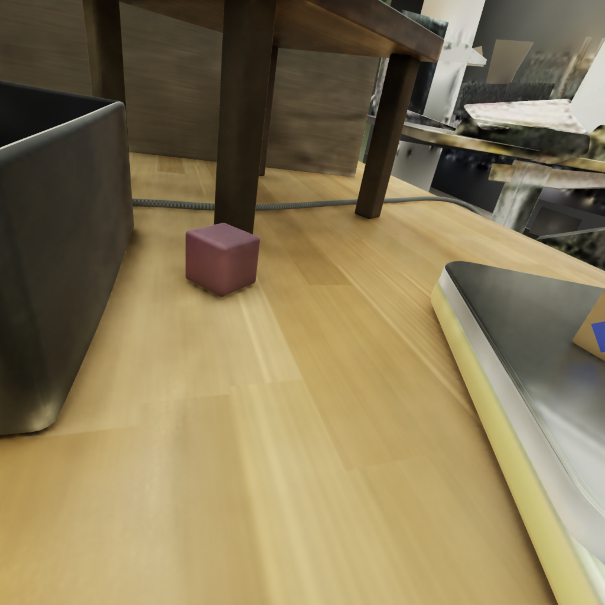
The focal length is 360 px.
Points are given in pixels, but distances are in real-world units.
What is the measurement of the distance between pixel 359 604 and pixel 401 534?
19mm

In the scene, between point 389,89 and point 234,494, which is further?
point 389,89

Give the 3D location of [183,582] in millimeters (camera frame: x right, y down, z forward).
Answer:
(-24, 56, 72)

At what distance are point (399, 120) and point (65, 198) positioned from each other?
0.276 m

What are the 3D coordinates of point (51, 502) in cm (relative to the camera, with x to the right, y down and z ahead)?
(-5.6, 4.5, 8.1)

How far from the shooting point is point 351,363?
0.471 feet

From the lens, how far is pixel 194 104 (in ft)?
1.400

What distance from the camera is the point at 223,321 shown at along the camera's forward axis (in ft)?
0.506

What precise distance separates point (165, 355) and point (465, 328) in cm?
11.5

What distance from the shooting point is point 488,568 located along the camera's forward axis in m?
0.084

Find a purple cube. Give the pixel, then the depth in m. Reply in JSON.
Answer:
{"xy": [216, 261], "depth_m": 0.162}

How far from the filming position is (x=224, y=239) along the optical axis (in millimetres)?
165

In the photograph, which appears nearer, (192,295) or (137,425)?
(137,425)

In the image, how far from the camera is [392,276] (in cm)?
22.9

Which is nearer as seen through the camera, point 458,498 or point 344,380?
point 458,498

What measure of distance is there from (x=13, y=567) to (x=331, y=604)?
0.205ft

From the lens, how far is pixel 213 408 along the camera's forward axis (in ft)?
0.369

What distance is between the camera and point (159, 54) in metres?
0.394
